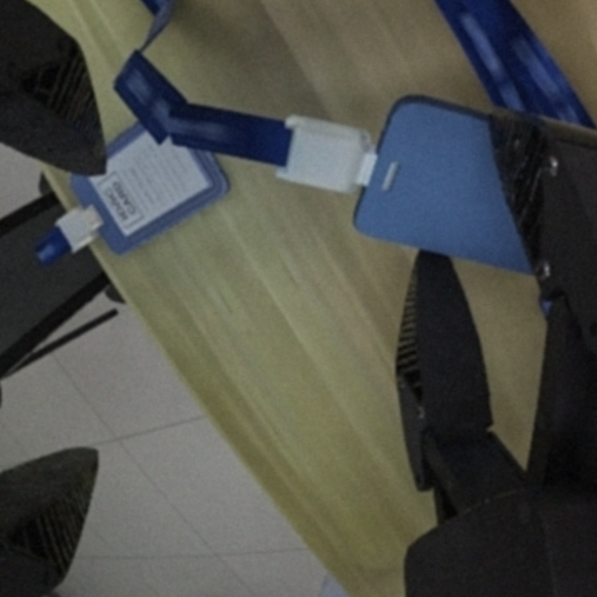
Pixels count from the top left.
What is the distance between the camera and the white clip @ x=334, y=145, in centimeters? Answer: Relative to the camera, the white clip @ x=334, y=145 sits at a depth of 18.4 centimetres.
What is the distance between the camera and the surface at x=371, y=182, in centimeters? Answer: Relative to the camera, the surface at x=371, y=182 sits at a depth of 19.6 centimetres.
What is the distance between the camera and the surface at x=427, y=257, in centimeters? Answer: Relative to the camera, the surface at x=427, y=257 sits at a depth of 22.1 centimetres.
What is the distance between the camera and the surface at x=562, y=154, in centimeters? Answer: Relative to the camera, the surface at x=562, y=154 sits at a depth of 11.4 centimetres.
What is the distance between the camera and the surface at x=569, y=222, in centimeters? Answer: Relative to the camera, the surface at x=569, y=222 sits at a depth of 11.1 centimetres.
